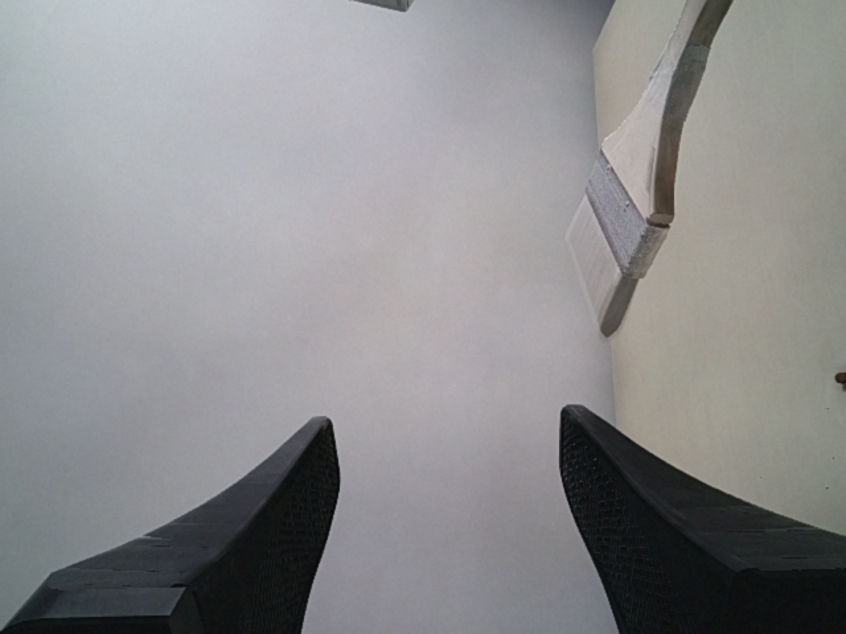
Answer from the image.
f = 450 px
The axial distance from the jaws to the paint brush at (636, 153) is 129mm.
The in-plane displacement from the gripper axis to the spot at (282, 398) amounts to 173mm to the left and 183mm down.
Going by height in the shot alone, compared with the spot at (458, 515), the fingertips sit higher.
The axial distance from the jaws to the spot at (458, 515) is 274mm.
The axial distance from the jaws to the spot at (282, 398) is 343mm.
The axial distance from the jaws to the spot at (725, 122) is 339mm.
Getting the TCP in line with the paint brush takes 96mm to the right and 76mm up.
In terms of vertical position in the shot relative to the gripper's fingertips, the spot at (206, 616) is further down.
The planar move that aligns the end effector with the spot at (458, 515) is 26mm to the right and 284mm down.
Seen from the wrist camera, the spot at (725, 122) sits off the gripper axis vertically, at 106mm up.
